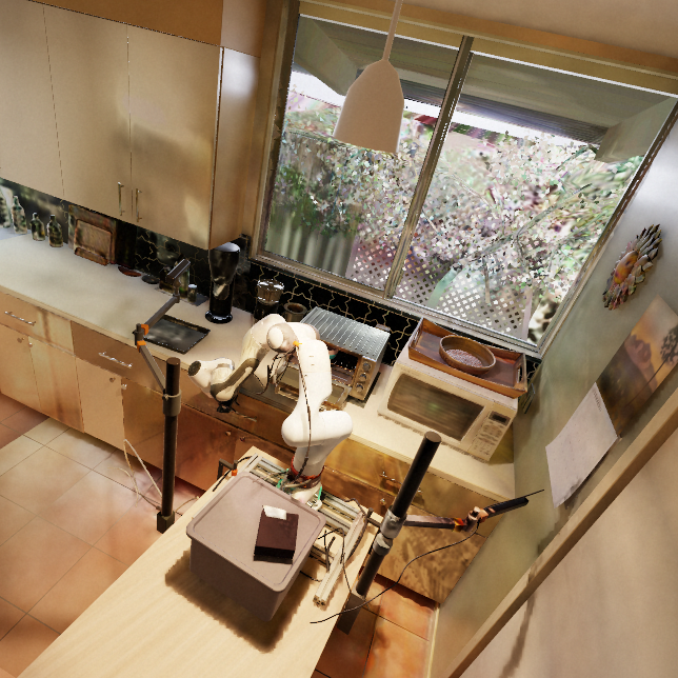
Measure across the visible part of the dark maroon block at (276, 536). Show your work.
Real span: about 14.0 cm
Endpoints: (273, 556), (282, 509)
Apparent span = sqrt((282 - 273)^2 + (556 - 509)^2) = 48 px
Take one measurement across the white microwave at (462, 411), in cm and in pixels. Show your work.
Real span: about 52.0 cm
Endpoints: (392, 369), (503, 436)
Apparent span = sqrt((503 - 392)^2 + (436 - 369)^2) = 130 px
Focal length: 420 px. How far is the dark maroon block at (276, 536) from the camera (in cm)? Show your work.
Depth = focal length * real span / apparent span = 420 * 14.0 / 48 = 122.5 cm
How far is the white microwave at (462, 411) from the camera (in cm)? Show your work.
Depth = focal length * real span / apparent span = 420 * 52.0 / 130 = 168.0 cm
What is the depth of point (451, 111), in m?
1.820
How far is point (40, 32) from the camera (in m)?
1.854
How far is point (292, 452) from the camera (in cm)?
202.1
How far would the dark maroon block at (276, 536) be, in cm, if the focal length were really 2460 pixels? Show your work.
Depth = focal length * real span / apparent span = 2460 * 14.0 / 48 = 717.5 cm
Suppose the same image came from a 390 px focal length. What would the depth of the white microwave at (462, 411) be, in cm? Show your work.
Depth = focal length * real span / apparent span = 390 * 52.0 / 130 = 156.0 cm
